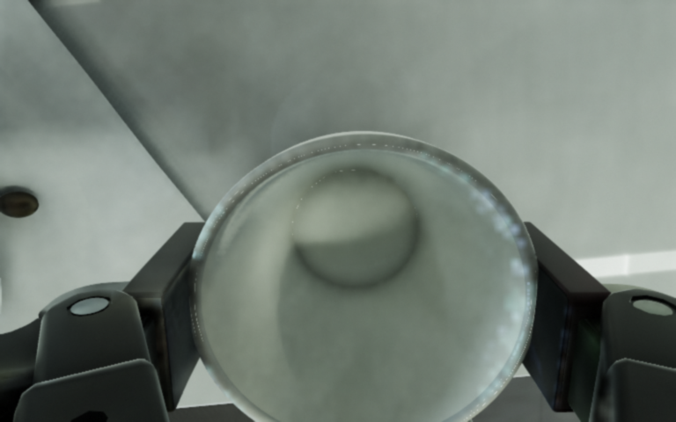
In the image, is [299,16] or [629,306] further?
[299,16]

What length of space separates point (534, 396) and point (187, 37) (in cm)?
131.8

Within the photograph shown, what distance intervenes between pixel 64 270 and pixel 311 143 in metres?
0.117

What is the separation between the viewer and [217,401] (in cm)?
18.2

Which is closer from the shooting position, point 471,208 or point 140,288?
point 140,288

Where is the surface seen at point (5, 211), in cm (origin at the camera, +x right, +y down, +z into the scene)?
(-9.7, 0.0, 14.9)

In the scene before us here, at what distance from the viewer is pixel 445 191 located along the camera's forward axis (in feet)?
0.356

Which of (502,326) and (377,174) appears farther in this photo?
(377,174)

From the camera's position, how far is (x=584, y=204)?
0.158m

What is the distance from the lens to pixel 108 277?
0.528 ft

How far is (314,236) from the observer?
132mm

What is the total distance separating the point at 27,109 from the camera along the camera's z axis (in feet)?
0.471

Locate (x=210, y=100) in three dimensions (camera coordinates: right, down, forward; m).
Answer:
(-0.036, -0.032, 0.146)

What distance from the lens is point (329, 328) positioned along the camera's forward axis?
0.126 metres

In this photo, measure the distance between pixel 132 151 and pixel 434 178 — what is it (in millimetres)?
89

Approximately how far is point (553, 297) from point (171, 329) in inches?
2.42

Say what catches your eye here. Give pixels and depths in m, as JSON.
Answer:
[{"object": "white cup", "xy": [418, 316], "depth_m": 0.123}, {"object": "coffee bean", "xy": [21, 207], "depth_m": 0.149}]

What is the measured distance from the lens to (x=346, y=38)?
0.462 ft
